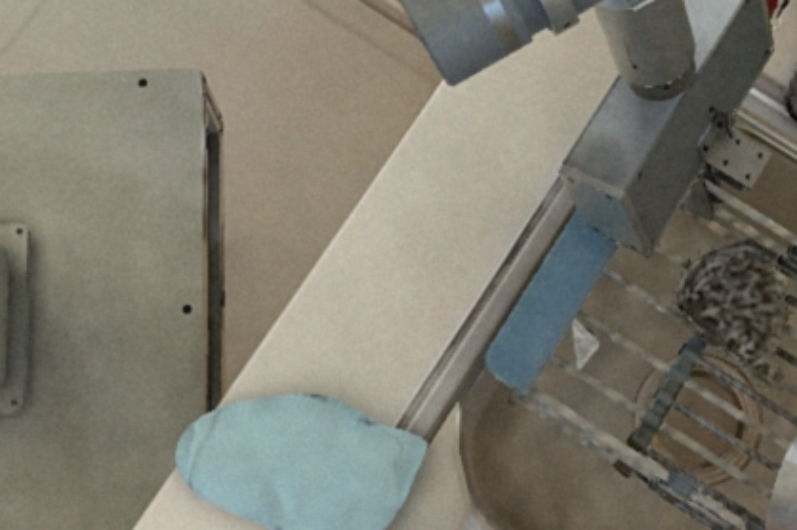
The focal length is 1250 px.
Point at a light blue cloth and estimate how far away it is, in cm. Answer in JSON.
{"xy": [296, 468], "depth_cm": 80.6}
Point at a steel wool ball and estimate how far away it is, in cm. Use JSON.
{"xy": [752, 309], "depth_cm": 86.2}
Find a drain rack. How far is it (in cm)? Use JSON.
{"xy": [561, 273], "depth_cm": 80.1}
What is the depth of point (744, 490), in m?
1.038
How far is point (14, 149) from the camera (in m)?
1.278
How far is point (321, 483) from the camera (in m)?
0.805
